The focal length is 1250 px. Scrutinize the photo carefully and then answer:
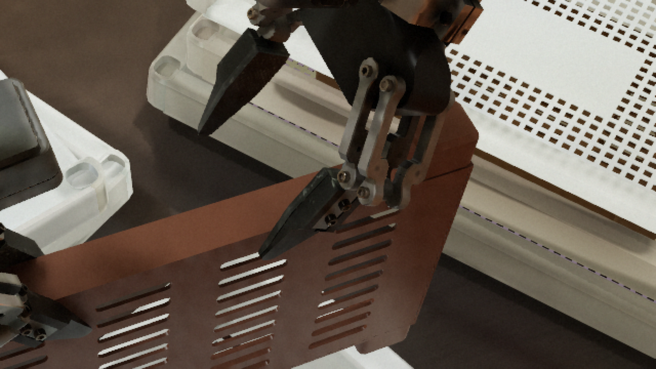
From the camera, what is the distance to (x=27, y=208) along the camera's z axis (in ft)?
2.81

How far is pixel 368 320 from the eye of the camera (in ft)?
2.40

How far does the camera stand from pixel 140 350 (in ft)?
2.08

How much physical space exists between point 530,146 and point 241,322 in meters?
0.33

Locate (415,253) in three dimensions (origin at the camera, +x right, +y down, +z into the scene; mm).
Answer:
(48, 38, 687)

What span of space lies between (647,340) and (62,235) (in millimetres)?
450

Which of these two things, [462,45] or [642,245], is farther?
[462,45]

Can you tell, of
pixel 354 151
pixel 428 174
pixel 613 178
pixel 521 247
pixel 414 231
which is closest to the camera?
pixel 354 151

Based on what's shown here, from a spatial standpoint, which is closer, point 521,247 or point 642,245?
point 642,245

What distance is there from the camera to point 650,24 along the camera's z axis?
105.7cm

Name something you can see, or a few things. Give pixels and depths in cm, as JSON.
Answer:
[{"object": "brown slotted panel", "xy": [370, 324], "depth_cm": 73.7}]

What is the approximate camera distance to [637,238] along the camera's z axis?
91.1cm

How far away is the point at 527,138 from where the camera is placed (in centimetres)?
91.3

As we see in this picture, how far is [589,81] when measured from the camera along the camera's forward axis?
3.316ft

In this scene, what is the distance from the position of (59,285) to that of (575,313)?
527 mm

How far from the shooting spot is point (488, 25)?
1.04 meters

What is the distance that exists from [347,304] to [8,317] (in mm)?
238

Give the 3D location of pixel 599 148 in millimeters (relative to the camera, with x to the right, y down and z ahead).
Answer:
(210, -28, 969)
